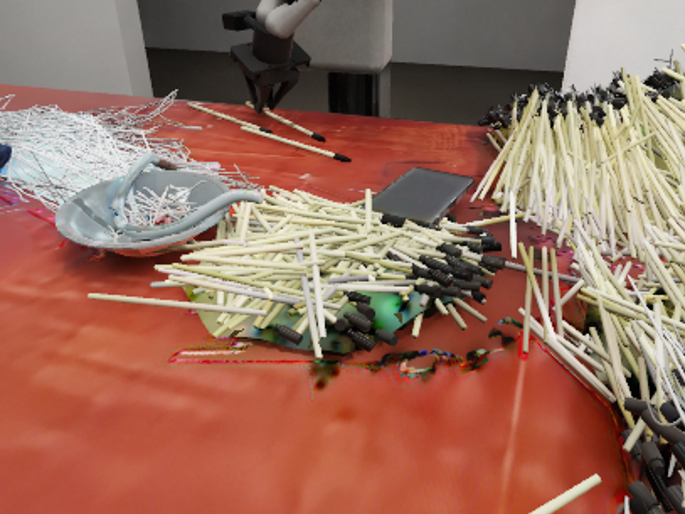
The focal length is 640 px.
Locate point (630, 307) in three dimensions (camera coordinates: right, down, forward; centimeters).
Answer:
(21.5, 3.8, 47.7)

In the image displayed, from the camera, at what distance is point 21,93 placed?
1118mm

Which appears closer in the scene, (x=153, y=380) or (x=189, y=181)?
(x=153, y=380)

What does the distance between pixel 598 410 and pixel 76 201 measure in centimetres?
52.8

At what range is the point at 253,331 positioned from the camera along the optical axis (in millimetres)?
515

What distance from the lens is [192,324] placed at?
541mm

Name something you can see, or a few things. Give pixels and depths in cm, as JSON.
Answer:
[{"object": "grey dish", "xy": [91, 216], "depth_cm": 66.8}, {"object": "black phone", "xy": [423, 192], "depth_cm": 71.3}]

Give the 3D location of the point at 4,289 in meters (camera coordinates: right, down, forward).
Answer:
(-0.312, 0.030, 0.592)

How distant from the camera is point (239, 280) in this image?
549 mm

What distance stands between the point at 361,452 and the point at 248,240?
249 millimetres

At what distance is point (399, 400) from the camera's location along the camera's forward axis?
0.46 meters

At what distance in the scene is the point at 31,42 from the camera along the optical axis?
216.5 centimetres

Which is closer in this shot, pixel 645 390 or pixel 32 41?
pixel 645 390

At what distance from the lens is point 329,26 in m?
1.02

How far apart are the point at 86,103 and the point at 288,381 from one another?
2.564ft

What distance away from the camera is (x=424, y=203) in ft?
2.25

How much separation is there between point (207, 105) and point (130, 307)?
56.3 cm

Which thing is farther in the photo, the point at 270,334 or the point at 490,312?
the point at 490,312
